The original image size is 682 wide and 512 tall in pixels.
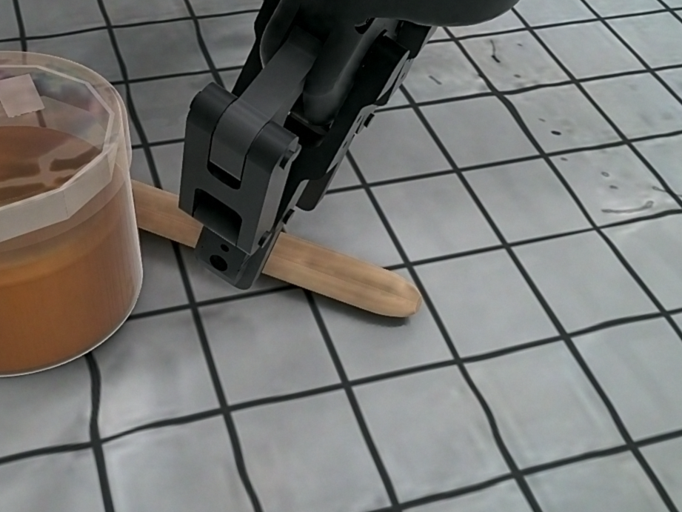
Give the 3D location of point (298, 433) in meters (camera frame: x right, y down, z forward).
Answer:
(-0.013, 0.053, 0.314)

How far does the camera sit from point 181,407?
1.050 feet

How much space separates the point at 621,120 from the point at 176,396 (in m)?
0.232

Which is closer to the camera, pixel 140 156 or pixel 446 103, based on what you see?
pixel 140 156

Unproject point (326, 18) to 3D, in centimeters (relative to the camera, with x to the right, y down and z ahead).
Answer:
(-0.3, -5.6, 24.9)

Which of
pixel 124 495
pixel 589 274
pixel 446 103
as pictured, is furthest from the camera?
pixel 446 103

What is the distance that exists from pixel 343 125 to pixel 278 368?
0.089 m

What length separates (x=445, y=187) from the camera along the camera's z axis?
0.405 meters

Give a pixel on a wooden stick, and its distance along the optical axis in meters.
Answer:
[358, 277], 0.344 meters

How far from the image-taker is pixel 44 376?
0.328 metres

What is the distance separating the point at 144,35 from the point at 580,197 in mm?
213

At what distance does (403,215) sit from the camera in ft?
1.285

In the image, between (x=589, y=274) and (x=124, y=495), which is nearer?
(x=124, y=495)

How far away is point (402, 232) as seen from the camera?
384 millimetres

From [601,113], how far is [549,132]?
0.029 metres

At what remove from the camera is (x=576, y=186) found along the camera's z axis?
408 millimetres

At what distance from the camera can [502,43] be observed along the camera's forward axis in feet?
1.599

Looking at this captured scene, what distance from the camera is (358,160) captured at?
416 millimetres
